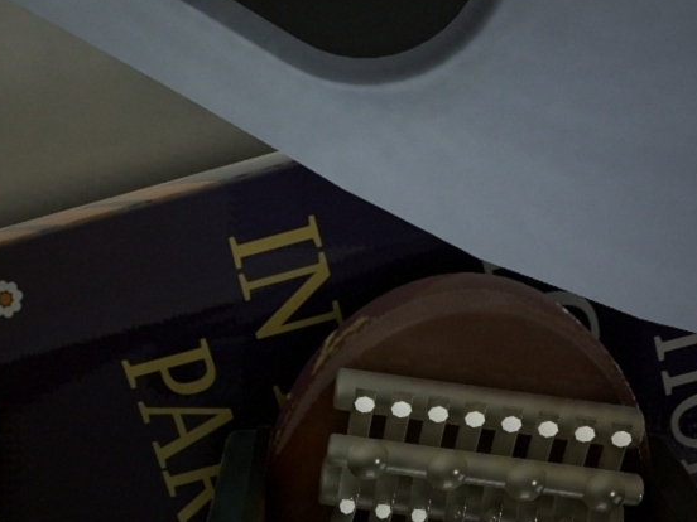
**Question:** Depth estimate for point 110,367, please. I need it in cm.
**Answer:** 13.8

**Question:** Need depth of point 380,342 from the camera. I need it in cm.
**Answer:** 11.1

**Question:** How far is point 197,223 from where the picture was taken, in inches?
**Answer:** 5.4

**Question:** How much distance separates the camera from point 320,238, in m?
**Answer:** 0.135

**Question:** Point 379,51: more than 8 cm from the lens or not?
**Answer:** Yes.

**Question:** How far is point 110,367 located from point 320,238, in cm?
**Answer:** 4.2

